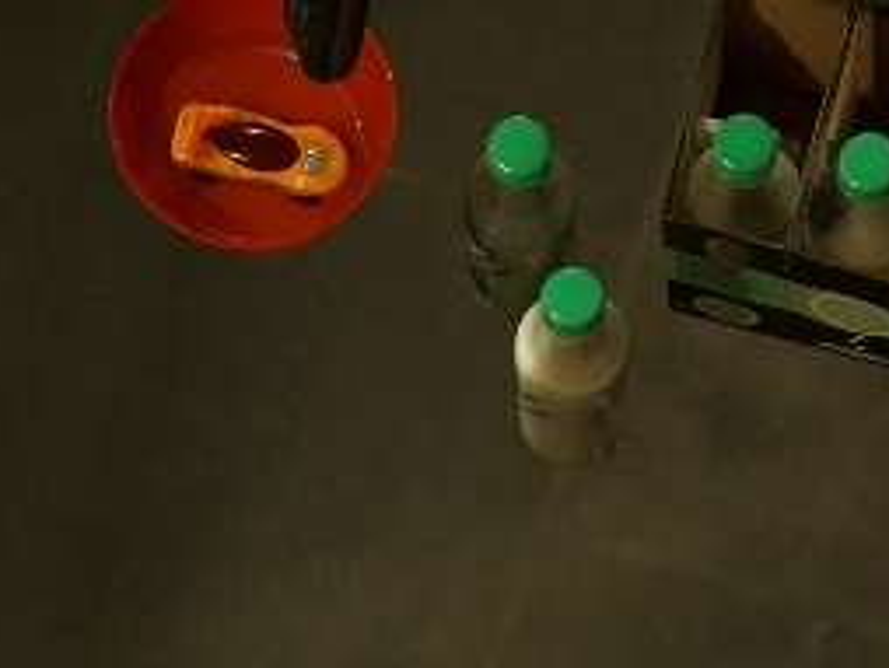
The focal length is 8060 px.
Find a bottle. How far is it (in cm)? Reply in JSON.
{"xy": [544, 243], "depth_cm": 325.8}
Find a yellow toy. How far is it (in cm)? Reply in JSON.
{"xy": [271, 148], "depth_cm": 335.2}
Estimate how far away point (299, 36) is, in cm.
322.8
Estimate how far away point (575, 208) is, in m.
3.261
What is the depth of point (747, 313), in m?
3.335
